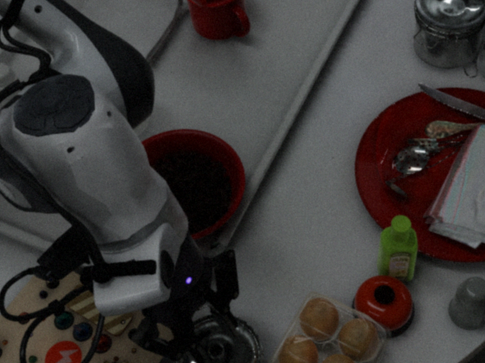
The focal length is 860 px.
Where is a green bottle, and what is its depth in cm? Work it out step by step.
Location: (393, 247)
Edge pixels: (379, 245), (417, 250)
Apparent size = √((417 − 379)² + (250 − 245)²) = 38 px
Actual size ≈ 4.3 cm
Depth = focal length × actual size / apparent size = 860 × 4.3 / 38 = 97.3 cm
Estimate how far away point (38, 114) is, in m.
0.682
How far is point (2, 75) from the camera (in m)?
1.144
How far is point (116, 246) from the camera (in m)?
0.739
